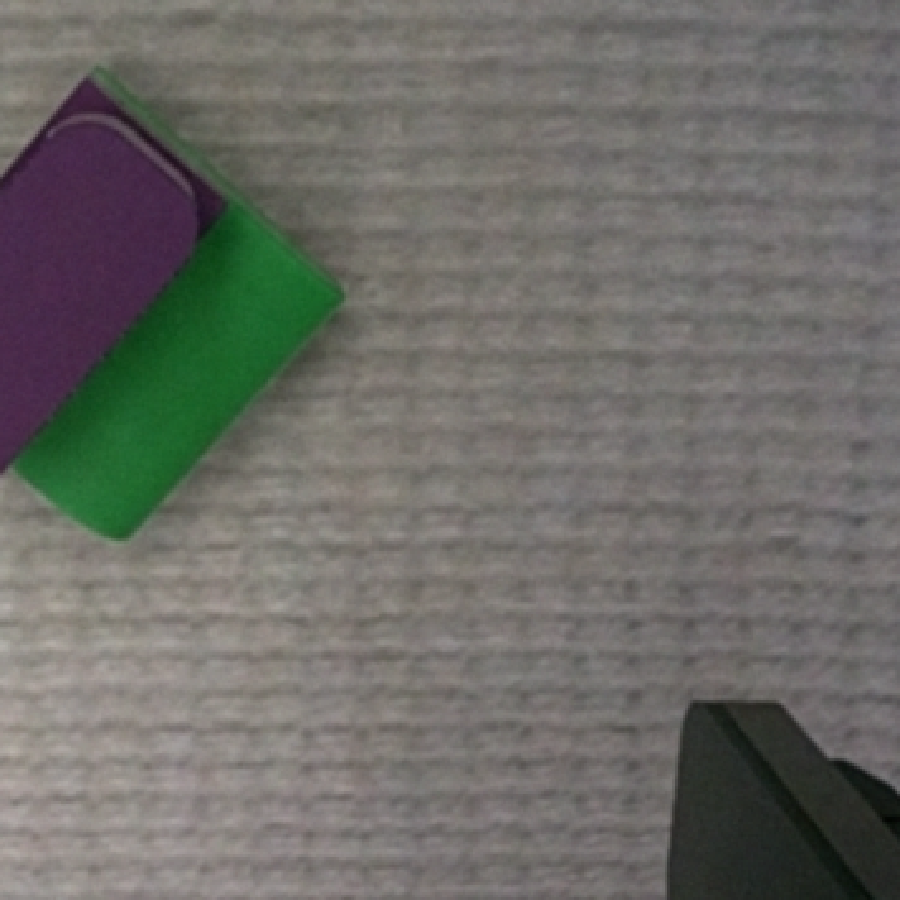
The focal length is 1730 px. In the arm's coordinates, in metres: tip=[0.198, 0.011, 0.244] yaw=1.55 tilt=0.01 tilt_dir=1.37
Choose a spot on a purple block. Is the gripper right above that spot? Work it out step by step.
Purple block: pixel (92, 200)
Going straight down, the gripper lands at: (167, 379)
Error right in the image ≈ -0.013 m
Error up in the image ≈ 0.036 m
Image right, in the arm's axes = (cos(yaw), sin(yaw)) = (cos(1.55), sin(1.55)) = (0.021, 1.000)
Image up, in the arm's axes = (-sin(yaw), cos(yaw)) = (-1.000, 0.021)
Move = error right * image right + error up * image up = -0.013 * (0.021, 1.000) + 0.036 * (-1.000, 0.021) = (-0.036, -0.012) m
New position = tip + move = (0.198, 0.011) + (-0.036, -0.012) = (0.162, -0.001) m
Length of the move = sqrt((-0.036)^2 + (-0.012)^2) = 0.038 m
Lined up (within 0.02 m)? 0.038 >= 0.02, so no
